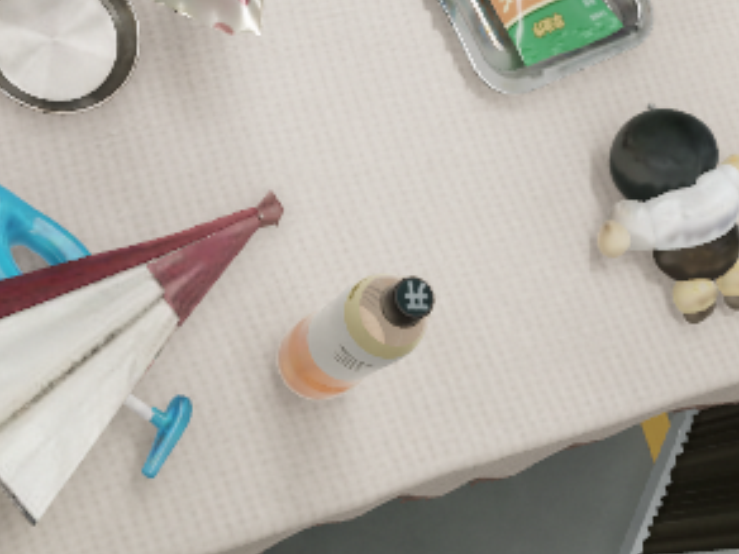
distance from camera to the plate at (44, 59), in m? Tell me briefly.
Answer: Maybe 1.018 m.
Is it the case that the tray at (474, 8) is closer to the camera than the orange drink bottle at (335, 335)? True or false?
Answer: False.
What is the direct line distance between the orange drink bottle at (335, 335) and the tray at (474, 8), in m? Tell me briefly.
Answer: Around 0.411 m.
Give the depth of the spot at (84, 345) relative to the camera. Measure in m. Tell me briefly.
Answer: Around 0.909 m.
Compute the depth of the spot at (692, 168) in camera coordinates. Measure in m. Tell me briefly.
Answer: Estimated at 1.124 m.
